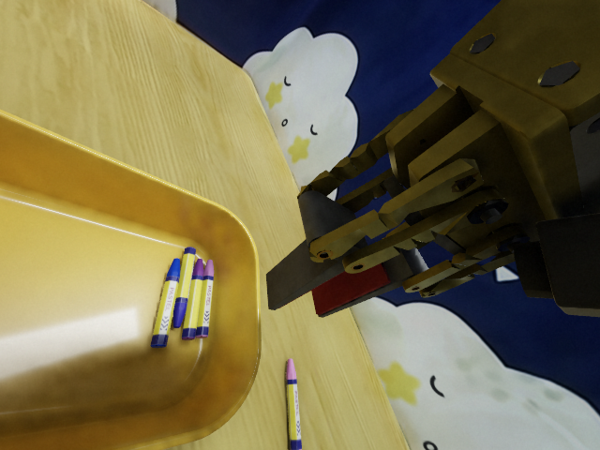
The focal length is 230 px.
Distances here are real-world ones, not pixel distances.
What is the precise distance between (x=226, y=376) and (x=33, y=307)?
0.133 metres

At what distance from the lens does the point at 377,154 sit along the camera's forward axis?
0.293 ft

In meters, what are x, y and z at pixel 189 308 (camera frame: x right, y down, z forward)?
(-0.099, 0.074, 0.192)

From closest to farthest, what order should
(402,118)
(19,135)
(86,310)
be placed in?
1. (402,118)
2. (19,135)
3. (86,310)

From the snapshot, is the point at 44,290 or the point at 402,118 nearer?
the point at 402,118

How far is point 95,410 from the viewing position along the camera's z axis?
129 mm

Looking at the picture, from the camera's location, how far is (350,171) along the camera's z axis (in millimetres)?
91

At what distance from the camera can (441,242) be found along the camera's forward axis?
99 millimetres

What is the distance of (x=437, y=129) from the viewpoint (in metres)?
0.075

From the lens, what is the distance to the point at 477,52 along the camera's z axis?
2.64 inches

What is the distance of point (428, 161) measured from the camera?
66 mm

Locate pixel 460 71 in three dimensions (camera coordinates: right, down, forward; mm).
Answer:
(44, -42, 66)

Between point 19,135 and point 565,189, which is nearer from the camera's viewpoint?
point 565,189

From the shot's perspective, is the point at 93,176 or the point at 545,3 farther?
the point at 93,176

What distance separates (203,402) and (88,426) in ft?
0.204

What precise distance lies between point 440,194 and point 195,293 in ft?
0.668

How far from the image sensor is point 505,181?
7.4cm

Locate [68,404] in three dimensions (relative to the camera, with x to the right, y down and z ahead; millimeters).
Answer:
(-138, 107, 123)

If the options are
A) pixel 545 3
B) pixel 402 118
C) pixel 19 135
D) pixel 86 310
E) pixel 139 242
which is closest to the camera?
pixel 545 3

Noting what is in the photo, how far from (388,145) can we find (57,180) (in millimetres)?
213

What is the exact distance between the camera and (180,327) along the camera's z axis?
18.7 cm

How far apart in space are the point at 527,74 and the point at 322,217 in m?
0.061

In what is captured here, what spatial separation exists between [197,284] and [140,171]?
0.359ft
